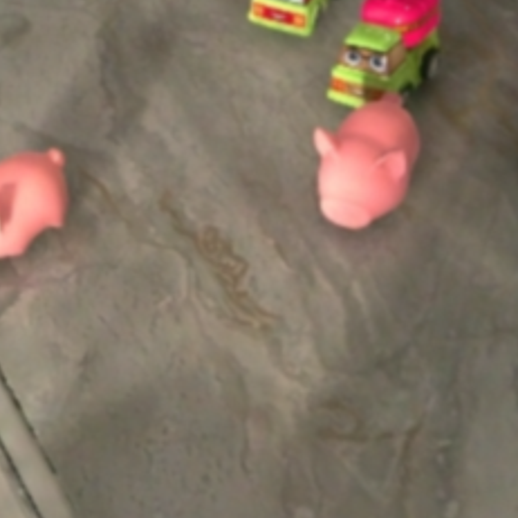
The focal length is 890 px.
> Tell me if the pink plastic toy @ <371, 140> would slide into a 6.3 centimetres opening without touching the sides. Reply YES or NO.
YES
